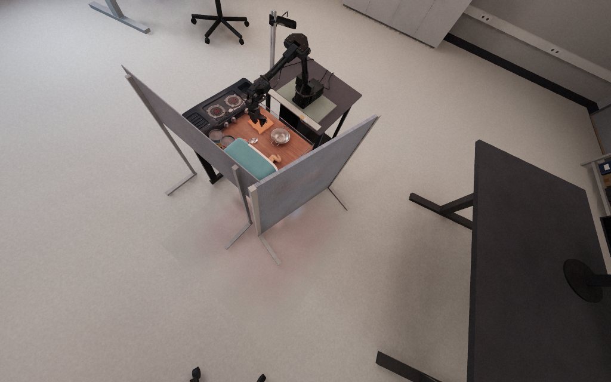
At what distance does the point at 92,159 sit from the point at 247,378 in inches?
73.70

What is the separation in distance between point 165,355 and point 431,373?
170.3cm

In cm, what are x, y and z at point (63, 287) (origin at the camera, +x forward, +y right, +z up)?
(117.5, -143.5, -57.2)

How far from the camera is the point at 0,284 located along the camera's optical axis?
1.130 meters

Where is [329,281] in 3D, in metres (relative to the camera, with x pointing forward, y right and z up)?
(1.459, 0.174, -0.666)

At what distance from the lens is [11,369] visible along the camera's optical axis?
1.013 m

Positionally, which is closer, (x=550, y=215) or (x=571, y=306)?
(x=571, y=306)

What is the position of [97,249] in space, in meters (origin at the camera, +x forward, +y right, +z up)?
(1.277, -1.341, -0.379)

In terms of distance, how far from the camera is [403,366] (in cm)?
130.5

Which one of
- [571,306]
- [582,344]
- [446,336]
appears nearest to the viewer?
[582,344]

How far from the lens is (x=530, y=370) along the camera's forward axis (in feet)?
2.551

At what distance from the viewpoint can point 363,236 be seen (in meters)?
1.648

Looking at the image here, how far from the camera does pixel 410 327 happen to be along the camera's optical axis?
1.437 meters

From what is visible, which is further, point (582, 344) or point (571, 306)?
point (571, 306)

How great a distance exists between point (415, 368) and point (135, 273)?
1.958 meters

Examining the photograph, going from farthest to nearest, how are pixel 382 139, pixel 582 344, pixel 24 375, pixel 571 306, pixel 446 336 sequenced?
1. pixel 382 139
2. pixel 446 336
3. pixel 24 375
4. pixel 571 306
5. pixel 582 344

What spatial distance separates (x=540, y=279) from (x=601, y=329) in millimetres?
309

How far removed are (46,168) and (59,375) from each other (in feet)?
4.287

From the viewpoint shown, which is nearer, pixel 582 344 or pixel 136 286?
pixel 582 344

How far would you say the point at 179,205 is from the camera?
1.477 metres

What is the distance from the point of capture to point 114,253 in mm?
1285

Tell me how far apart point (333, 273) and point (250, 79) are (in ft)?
6.810

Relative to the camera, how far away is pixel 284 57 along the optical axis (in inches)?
31.19
